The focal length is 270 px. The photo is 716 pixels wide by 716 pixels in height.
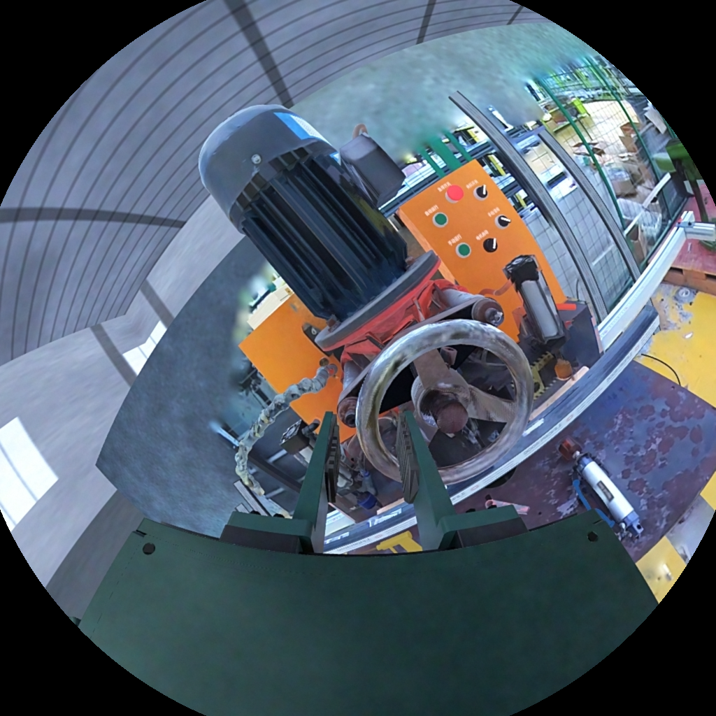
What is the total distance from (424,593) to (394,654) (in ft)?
0.056

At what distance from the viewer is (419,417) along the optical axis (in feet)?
0.555

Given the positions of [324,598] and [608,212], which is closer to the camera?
[324,598]

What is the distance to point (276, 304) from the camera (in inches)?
21.53

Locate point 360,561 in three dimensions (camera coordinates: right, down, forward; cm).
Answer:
(0.1, 5.1, 5.4)

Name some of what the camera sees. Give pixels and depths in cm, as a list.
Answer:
- long profile bar [604, 377]: 36.4 cm
- metal handwheel [424, 359]: 13.8 cm
- grey profile bar [570, 242]: 89.5 cm

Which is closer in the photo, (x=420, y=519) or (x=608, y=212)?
(x=420, y=519)

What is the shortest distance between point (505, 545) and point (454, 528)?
0.054 ft

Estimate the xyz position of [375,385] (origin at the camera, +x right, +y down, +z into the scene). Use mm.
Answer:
(9, 14, 137)

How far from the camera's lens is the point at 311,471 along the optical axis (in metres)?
0.098

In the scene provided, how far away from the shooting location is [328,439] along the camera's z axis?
120 millimetres

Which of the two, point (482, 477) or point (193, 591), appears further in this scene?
point (482, 477)

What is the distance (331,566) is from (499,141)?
1.453 m

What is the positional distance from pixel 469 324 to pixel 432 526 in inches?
3.77

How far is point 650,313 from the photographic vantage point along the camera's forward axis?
1.065ft

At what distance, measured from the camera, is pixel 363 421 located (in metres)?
0.145

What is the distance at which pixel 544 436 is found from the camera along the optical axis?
15.85 inches

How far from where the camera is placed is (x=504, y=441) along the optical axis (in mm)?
155
